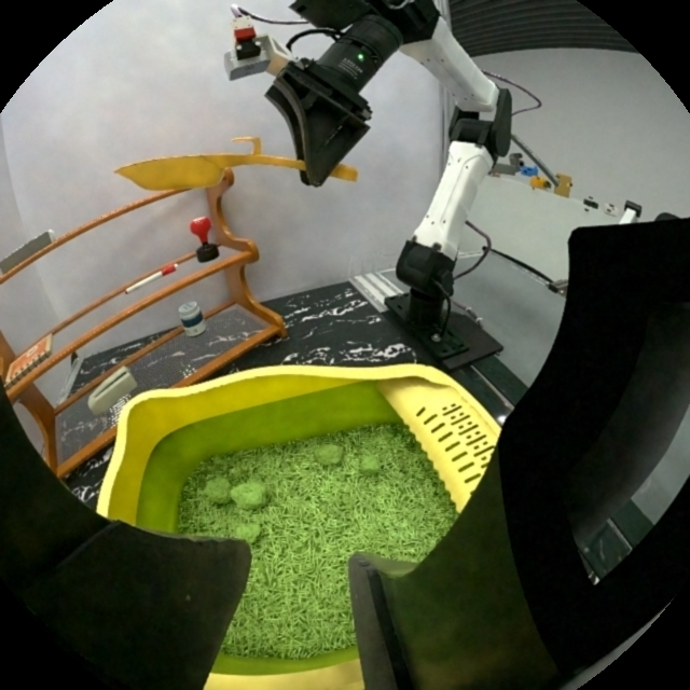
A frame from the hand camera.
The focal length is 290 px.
Question: What is the distance between the camera and the stapler located at (109,396)?
A: 35.3 cm
B: 18.6 cm
Answer: A

Question: between the spot at pixel (464,375) and the litter scoop located at (185,169) which is further from camera
A: the litter scoop located at (185,169)
B: the spot at pixel (464,375)
Answer: B

Question: How much is the distance from the stapler located at (109,396) to the orange booklet located at (42,348)?
A: 3.6 cm
B: 27.9 cm
C: 7.2 cm
D: 14.2 cm
Answer: D

Question: I'm wondering how far the spot at pixel (254,251) is from the litter scoop located at (185,169).
A: 43.4 cm
B: 26.6 cm
C: 16.3 cm
D: 70.8 cm
Answer: B

Question: Judge whether the spot at pixel (375,375) lies more than 20 cm away from the camera.
A: No
B: Yes
Answer: B

Question: If you stretched a string from the spot at pixel (145,114) straight to the spot at pixel (284,438), how long would it be?
A: 28.1 cm
B: 59.9 cm
C: 13.2 cm
Answer: B

Question: please estimate depth for the orange booklet located at (42,348)
A: 123.4 cm
B: 270.3 cm
C: 56.4 cm
D: 25.7 cm
Answer: D

